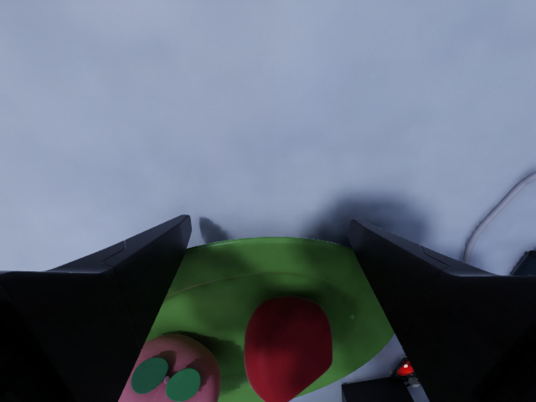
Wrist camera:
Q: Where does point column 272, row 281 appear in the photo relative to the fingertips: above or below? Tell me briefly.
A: In the photo, point column 272, row 281 is below the fingertips.
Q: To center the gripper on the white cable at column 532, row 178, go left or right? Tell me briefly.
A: Right!
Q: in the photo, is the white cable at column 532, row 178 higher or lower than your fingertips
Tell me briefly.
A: In the photo, the white cable at column 532, row 178 appears higher than the fingertips.
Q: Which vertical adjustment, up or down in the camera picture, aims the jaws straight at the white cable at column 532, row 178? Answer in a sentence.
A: Go up to aim at the white cable at column 532, row 178.
